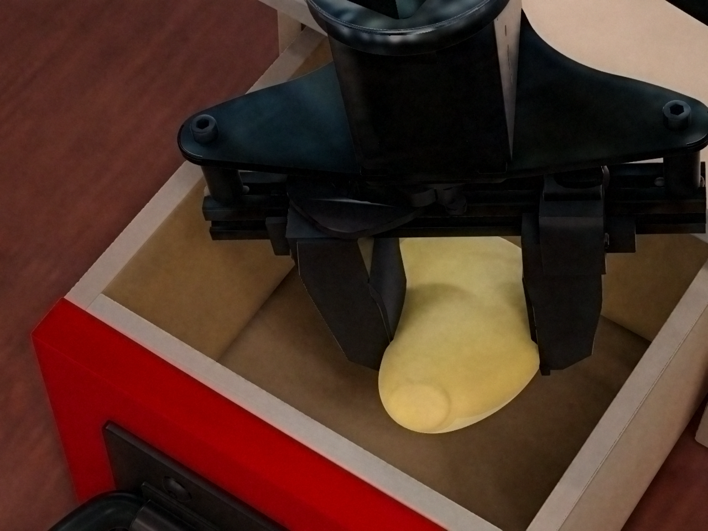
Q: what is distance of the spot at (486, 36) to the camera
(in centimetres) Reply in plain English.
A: Close to 29.6 cm.
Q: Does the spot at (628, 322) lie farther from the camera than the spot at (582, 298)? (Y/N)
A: Y.
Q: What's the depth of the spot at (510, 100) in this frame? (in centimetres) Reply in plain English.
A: It's 32.2 cm away.
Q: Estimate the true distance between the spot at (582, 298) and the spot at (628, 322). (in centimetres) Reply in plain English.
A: About 11.3 cm, straight-line.
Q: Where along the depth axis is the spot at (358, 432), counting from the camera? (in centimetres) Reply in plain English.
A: Around 44.2 cm.
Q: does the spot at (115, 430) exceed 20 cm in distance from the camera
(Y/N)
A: Y.
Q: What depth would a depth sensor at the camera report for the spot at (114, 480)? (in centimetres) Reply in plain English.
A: Roughly 39.8 cm.
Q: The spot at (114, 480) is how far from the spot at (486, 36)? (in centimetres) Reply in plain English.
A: My estimate is 15.4 cm.
